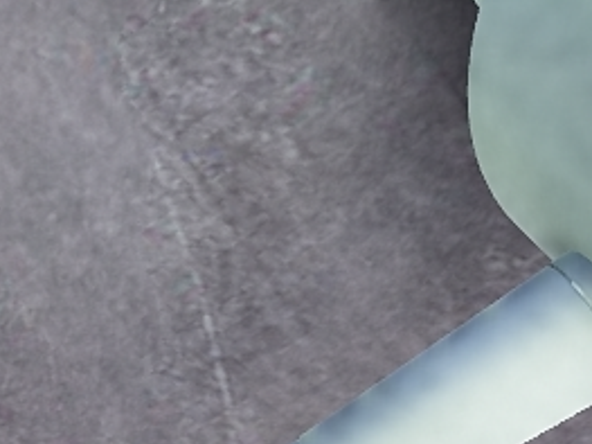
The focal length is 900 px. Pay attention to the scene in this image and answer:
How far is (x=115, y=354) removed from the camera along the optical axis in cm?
31.3

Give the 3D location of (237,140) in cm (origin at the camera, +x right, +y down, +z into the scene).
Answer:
(-1.9, -2.5, 28.4)

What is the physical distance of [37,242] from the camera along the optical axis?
0.914ft

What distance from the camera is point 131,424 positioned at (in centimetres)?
33.3

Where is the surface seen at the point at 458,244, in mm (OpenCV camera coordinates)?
(55, 8, 337)

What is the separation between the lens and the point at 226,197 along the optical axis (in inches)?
11.56

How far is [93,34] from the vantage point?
250 millimetres

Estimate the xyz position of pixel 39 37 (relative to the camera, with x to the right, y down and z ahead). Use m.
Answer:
(-0.072, -0.052, 0.245)

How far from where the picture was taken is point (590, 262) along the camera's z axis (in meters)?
0.206

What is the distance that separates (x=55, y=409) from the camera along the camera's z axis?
317 mm

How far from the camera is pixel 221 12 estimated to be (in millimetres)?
260

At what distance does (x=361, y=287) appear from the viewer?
334 millimetres
